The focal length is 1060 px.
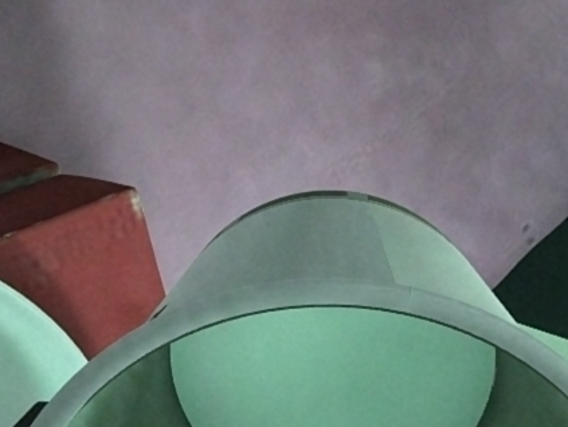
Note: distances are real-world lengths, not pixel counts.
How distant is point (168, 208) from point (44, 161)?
9.1 cm

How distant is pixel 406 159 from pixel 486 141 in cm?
5.3

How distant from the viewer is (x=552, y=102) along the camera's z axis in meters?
0.547

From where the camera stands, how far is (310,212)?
160mm

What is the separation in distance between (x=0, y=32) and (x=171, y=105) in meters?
0.072

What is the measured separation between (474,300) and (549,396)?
2.9cm

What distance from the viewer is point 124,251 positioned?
0.303 m

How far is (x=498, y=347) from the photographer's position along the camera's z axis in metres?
0.109

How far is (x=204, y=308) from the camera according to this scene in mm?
108

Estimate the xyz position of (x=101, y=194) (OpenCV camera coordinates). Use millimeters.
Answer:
(-51, -5, 301)

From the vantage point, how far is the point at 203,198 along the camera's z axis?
1.438 ft

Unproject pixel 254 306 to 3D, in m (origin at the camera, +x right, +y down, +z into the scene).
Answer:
(-0.003, 0.009, 0.107)

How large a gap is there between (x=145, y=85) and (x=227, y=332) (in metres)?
0.247

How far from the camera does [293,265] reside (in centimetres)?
12.6

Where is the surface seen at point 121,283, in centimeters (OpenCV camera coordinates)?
(-4.6, 2.0, 30.4)

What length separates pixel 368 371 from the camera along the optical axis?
18.3cm

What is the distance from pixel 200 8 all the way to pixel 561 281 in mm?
539

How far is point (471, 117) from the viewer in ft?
1.693
